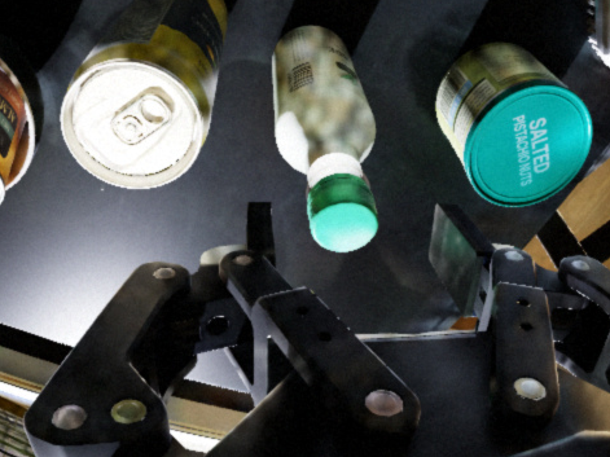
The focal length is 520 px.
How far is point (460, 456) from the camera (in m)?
0.070
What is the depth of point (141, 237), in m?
0.407
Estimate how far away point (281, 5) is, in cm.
29.7
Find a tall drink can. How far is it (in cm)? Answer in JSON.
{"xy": [139, 69], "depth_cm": 17.4}
